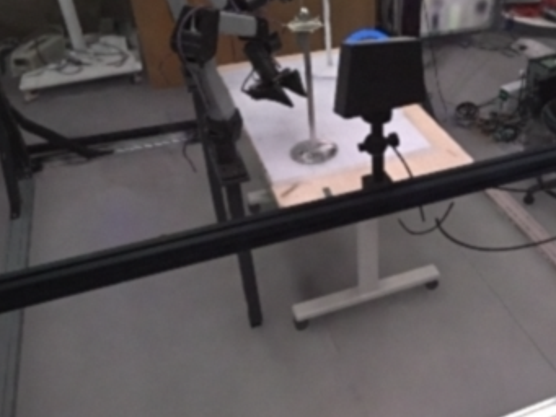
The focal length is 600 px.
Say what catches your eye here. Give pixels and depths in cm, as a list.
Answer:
- metal stand (322, 147): 179.1 cm
- white stand (323, 62): 230.3 cm

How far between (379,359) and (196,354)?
603mm

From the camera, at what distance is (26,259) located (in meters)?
2.583

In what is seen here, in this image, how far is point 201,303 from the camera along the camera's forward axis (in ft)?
7.495

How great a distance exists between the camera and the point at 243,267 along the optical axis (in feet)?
6.529

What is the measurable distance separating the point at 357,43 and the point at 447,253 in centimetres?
164.2

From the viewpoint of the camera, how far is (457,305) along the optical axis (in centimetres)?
210.5

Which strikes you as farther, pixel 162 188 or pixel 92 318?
pixel 162 188

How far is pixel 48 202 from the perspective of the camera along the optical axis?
2.915 metres

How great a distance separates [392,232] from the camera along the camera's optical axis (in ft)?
8.119

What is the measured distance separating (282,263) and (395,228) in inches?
19.28

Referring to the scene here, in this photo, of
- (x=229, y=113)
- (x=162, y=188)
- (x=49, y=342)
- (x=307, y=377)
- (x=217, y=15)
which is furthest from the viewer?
(x=162, y=188)

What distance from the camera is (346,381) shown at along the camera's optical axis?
191.9cm

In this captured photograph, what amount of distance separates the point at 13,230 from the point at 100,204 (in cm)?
34.0

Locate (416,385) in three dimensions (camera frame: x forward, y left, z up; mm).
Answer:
(1868, -438, -557)

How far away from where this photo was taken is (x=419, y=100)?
2.883 ft

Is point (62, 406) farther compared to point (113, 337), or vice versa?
point (113, 337)

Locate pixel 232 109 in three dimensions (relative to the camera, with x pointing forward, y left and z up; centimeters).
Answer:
(167.5, 11.5, 26.8)
